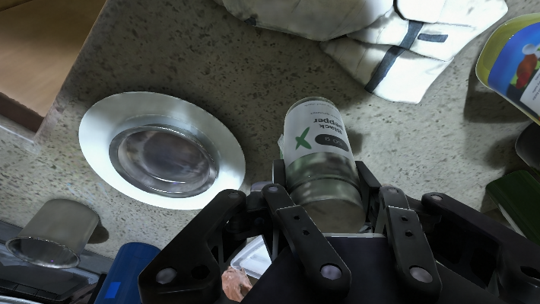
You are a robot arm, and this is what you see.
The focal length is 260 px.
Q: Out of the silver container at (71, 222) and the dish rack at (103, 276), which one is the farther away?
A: dish rack
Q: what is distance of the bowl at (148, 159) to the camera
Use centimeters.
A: 38.8
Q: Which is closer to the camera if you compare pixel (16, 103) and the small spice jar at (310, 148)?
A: small spice jar at (310, 148)
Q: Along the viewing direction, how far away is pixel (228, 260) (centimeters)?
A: 11.6
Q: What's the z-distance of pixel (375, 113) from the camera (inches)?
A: 13.1
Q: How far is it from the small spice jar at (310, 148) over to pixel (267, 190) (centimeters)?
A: 3.9
